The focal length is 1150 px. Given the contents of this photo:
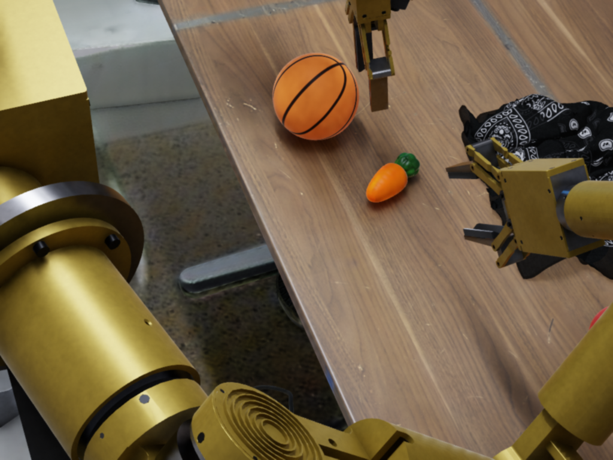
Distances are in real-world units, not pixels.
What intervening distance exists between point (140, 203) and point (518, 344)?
1413mm

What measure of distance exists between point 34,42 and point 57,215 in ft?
0.496

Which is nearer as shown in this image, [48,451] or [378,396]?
[48,451]

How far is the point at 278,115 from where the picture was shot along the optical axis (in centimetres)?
152.5

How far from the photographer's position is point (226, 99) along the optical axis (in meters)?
1.611

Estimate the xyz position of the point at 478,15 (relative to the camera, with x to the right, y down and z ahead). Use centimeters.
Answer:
(26.3, -32.9, 175.6)

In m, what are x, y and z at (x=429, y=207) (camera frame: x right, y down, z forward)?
(0.161, -0.029, 1.502)

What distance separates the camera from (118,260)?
33.83 inches

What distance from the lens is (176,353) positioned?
30.58 inches

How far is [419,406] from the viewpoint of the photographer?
4.292ft

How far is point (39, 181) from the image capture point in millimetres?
883

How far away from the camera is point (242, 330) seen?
2409 millimetres

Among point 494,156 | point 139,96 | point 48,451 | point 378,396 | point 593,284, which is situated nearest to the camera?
point 48,451

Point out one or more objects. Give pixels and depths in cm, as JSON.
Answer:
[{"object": "orange basketball", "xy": [310, 83], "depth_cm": 148.2}, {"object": "orange carrot", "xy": [401, 171], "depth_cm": 148.9}]

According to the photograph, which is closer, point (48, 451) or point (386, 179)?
point (48, 451)

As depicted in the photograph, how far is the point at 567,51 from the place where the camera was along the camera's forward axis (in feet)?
5.620

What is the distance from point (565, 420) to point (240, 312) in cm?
155.7

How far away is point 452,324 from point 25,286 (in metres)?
0.707
